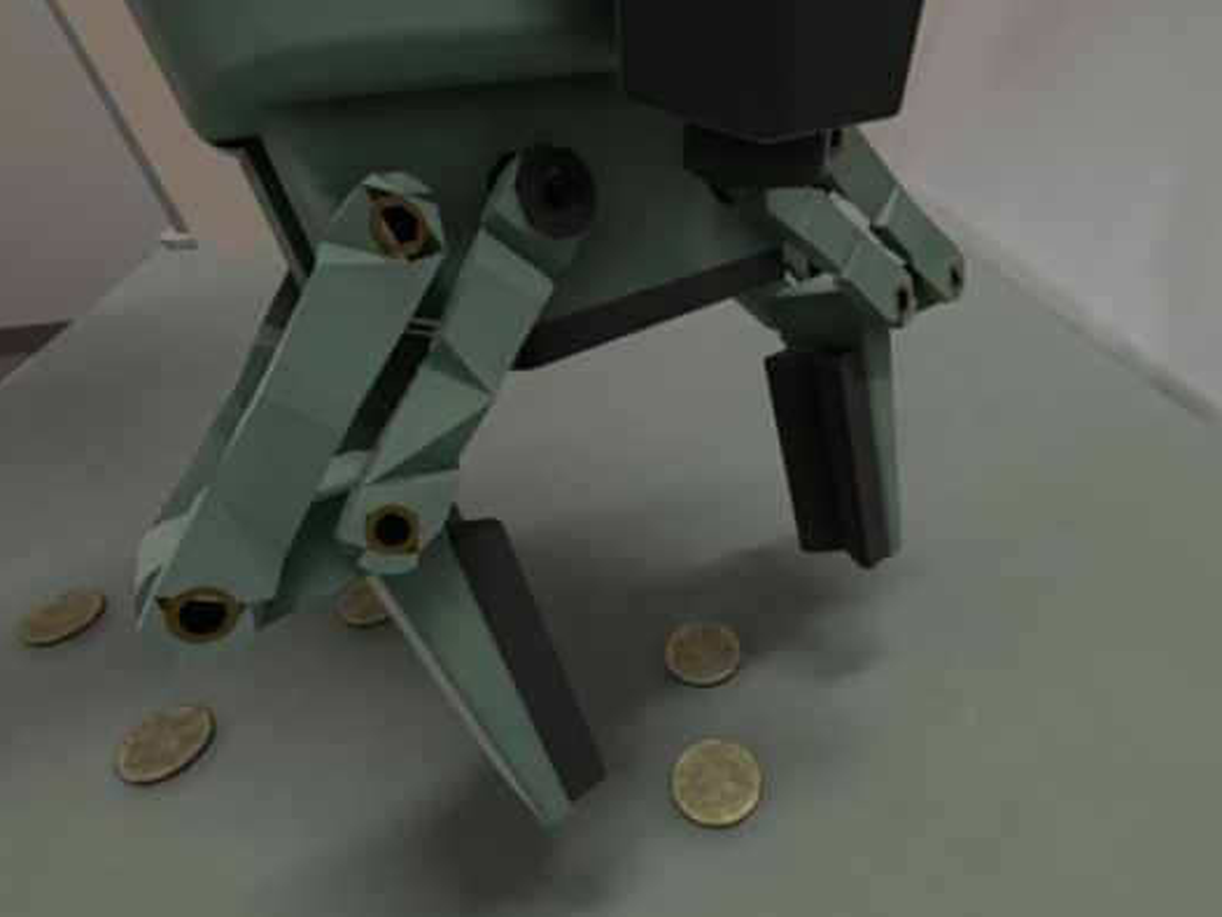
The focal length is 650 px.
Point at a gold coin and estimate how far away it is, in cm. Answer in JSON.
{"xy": [710, 768], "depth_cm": 15.7}
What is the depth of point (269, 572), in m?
0.069
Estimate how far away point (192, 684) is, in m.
0.184
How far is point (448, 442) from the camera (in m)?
0.078
